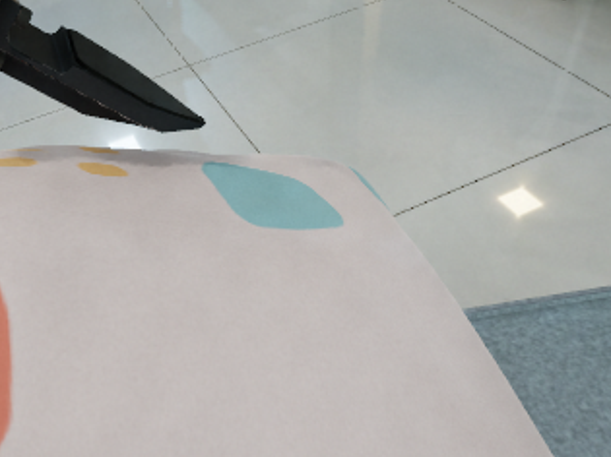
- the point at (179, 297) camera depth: 6.1 inches
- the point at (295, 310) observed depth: 6.8 inches
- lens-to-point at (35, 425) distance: 4.9 inches
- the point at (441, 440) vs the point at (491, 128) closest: The point at (441, 440)
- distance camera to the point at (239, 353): 6.1 inches
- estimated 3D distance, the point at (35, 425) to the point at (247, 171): 5.0 inches
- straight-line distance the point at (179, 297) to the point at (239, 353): 0.8 inches
